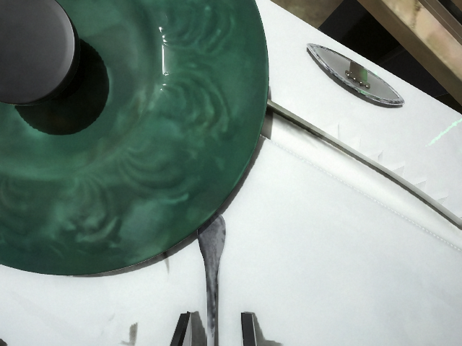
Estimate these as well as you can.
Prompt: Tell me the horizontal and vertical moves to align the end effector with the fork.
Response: left by 0.1 centimetres and up by 6.3 centimetres

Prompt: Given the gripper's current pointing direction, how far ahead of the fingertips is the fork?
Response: roughly 0.7 centimetres

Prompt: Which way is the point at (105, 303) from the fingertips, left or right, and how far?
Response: left by 7.5 centimetres

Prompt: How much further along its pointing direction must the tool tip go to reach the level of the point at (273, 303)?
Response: roughly 1.0 centimetres

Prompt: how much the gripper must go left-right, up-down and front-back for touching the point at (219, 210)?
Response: right by 0.1 centimetres, up by 7.2 centimetres and forward by 1.0 centimetres

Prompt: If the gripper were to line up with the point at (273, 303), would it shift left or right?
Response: right

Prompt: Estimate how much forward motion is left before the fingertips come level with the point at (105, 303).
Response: roughly 1.0 centimetres

